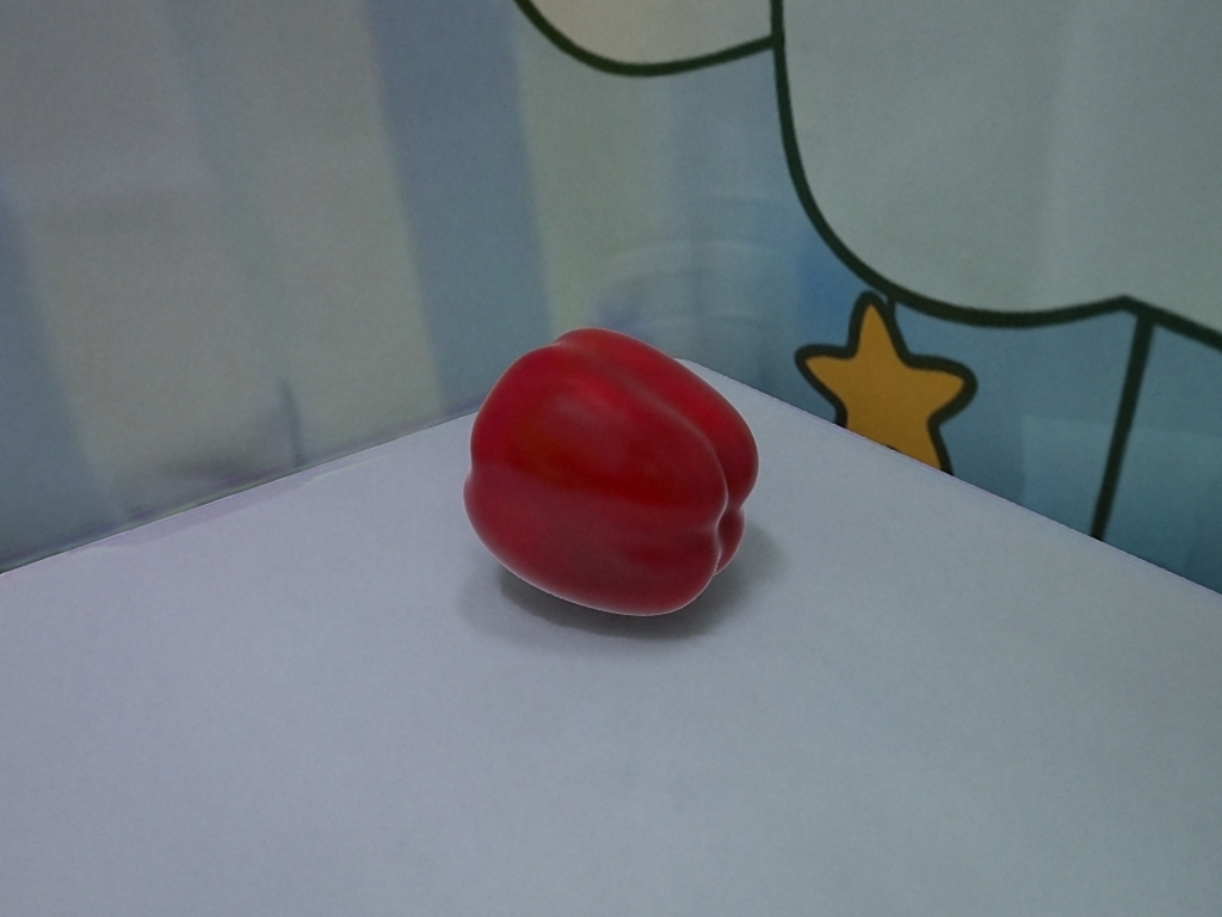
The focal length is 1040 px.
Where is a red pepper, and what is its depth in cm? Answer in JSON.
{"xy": [661, 487], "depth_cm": 28.2}
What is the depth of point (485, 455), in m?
0.294
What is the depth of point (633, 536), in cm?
28.7
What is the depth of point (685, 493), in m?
0.283
